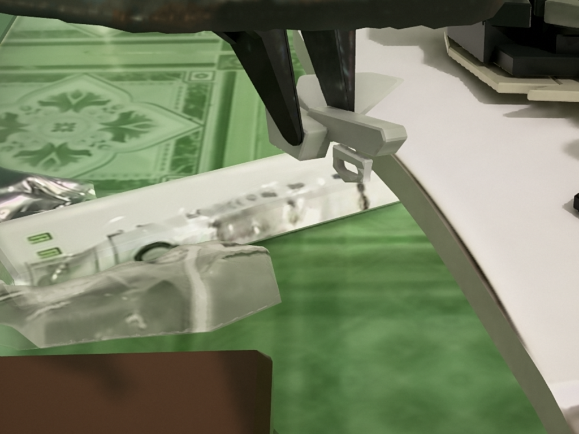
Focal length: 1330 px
The camera sees the clear plastic bag at column 223, row 283 at a depth of 78 cm.
The spot at column 133, row 55 is farther from the camera than the spot at column 284, row 312 by 38 cm.
Of the spot at column 162, row 248 and the spot at column 266, row 82, the one farther from the camera is the spot at column 162, row 248.
From where the picture was taken, the spot at column 164, row 147 is about 101 cm away.
Comparing the spot at column 53, row 85 and the spot at column 68, row 13, the smaller distance from the camera belongs to the spot at column 68, row 13.
The spot at column 162, row 248 lies at a distance from the clear plastic bag at column 223, row 283 of about 7 cm.
